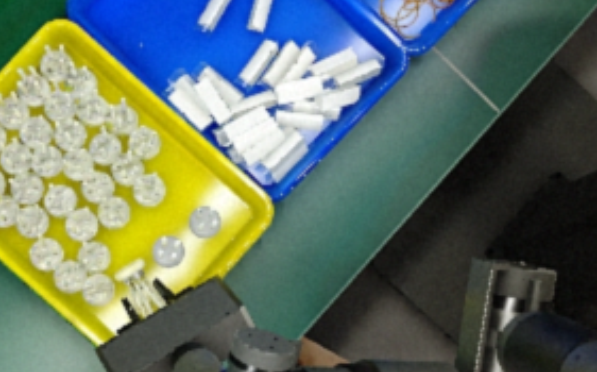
pixel (124, 149) depth estimate ... 1.47 meters
pixel (171, 309) depth estimate ... 1.34 meters
pixel (487, 183) depth estimate ... 2.27 meters
pixel (20, 224) depth estimate ... 1.42 meters
pixel (549, 256) depth estimate ... 2.05 meters
pixel (22, 173) depth estimate ... 1.39 meters
